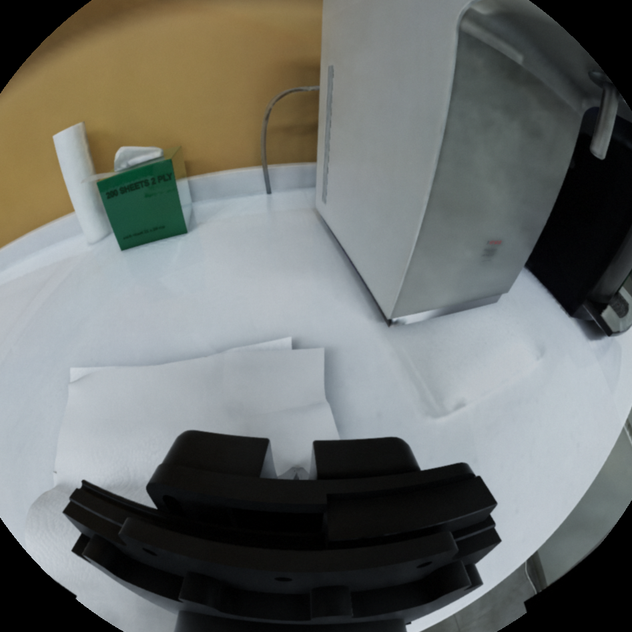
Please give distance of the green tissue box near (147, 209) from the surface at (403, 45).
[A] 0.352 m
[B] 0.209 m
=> [A] 0.352 m
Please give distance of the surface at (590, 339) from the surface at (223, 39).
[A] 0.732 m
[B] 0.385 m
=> [A] 0.732 m
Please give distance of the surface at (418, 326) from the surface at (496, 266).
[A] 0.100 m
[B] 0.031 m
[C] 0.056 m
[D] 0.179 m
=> [A] 0.100 m
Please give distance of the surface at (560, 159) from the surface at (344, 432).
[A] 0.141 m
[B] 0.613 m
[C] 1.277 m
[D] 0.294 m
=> [D] 0.294 m
